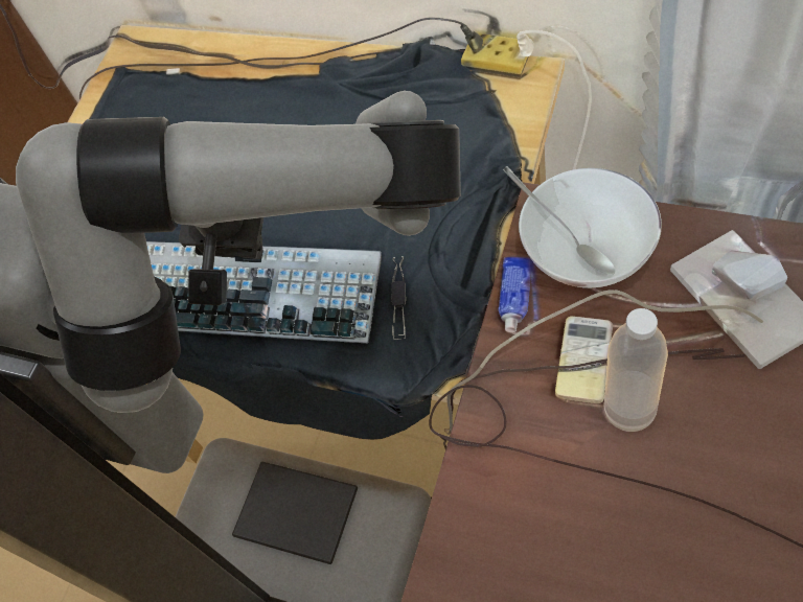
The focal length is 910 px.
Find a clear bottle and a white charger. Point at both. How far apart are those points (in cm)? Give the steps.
Clear bottle: pixel (635, 375), depth ≈ 93.8 cm
White charger: pixel (747, 268), depth ≈ 111.4 cm
Offset in the image plane ≈ 21.7 cm
Depth offset = 111.4 − 93.8 = 17.6 cm
Total distance = √(offset in the image plane² + depth offset²) = √(21.7² + 17.6²) = 27.9 cm
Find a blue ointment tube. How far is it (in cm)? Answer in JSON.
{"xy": [510, 269], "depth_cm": 120.3}
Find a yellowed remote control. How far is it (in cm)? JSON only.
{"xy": [594, 334], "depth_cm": 112.1}
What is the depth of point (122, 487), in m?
1.024
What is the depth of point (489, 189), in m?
1.295
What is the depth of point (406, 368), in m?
1.175
